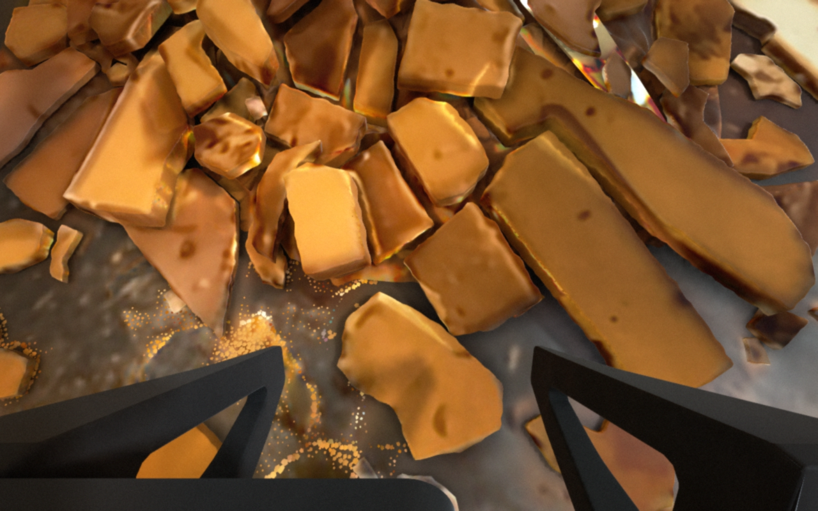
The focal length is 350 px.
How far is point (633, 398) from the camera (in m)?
0.068
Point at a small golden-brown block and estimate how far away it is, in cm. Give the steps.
Position in the image: (464, 163)
Endpoints: (411, 101), (469, 194)
Size in pixels = √((469 - 411)² + (194 - 101)²) = 110 px
True size ≈ 5.2 cm
Depth = focal length · true size / size in pixels = 350 · 5.2 / 110 = 16.5 cm
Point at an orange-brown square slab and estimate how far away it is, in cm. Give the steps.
Position in the image: (500, 285)
Endpoints: (440, 226), (502, 323)
Size in pixels = √((502 - 440)² + (323 - 226)²) = 115 px
True size ≈ 5.0 cm
Depth = focal length · true size / size in pixels = 350 · 5.0 / 115 = 15.2 cm
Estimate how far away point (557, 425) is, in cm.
10.0
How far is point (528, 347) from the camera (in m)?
0.169
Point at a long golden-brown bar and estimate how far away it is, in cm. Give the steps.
Position in the image: (708, 234)
Endpoints: (629, 214), (682, 133)
Size in pixels = √((682 - 629)² + (214 - 133)²) = 97 px
True size ≈ 4.4 cm
Depth = focal length · true size / size in pixels = 350 · 4.4 / 97 = 15.9 cm
